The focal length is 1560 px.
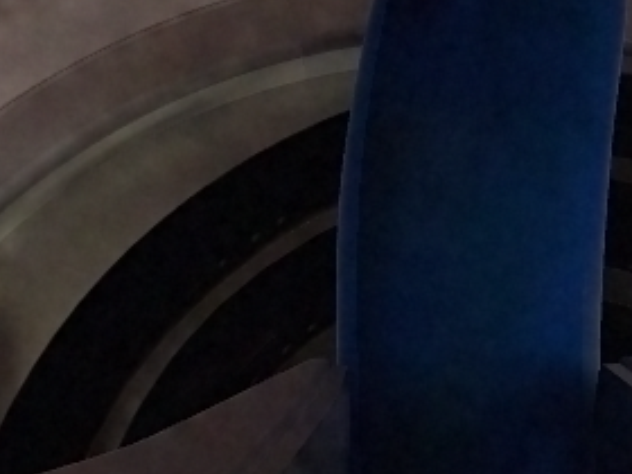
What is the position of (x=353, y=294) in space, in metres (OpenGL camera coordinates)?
(0.002, -0.004, -0.101)

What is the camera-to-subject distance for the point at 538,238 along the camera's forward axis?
0.099 metres

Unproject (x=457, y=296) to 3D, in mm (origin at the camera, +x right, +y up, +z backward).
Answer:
(9, -4, -98)

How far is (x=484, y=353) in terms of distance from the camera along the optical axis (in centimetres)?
9.6

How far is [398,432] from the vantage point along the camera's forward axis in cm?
9.6

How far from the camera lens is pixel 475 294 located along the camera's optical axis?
0.098 m

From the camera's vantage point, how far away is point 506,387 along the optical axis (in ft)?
0.314

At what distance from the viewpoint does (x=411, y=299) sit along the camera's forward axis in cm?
9.8

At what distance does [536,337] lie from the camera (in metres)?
0.097

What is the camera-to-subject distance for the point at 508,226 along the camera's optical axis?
9.9cm

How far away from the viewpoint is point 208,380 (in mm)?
124
